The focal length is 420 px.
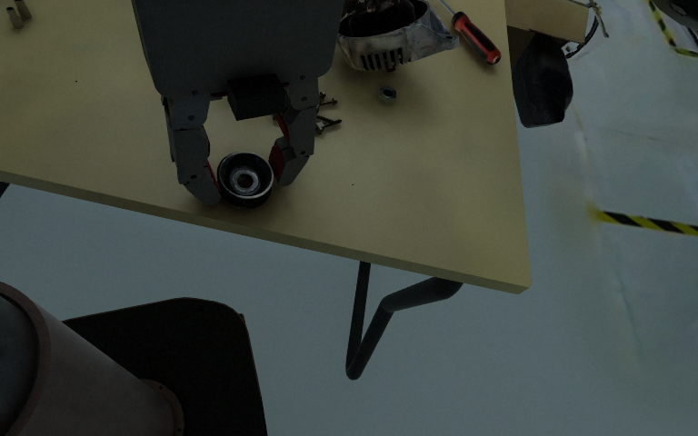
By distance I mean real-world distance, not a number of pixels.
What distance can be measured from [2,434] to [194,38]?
29.8cm

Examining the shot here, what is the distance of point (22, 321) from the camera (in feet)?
0.999

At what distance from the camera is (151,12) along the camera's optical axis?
26.0 cm

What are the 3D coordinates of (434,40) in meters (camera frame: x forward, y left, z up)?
(0.562, -0.116, 0.239)

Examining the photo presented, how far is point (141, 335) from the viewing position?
874mm

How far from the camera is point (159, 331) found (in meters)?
0.885

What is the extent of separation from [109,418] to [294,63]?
40.5cm

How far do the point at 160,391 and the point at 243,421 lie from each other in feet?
0.563

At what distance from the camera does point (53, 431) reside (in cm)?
32.5

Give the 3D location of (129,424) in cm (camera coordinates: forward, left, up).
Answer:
(50.9, 26.7, -25.2)

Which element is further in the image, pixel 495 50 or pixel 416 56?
pixel 495 50

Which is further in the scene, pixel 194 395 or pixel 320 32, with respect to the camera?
pixel 194 395

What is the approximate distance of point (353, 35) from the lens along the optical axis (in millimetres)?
587

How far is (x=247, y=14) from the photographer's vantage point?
289mm

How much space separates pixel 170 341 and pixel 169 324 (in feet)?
0.116

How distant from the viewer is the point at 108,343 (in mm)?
854

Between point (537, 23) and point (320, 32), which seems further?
point (537, 23)
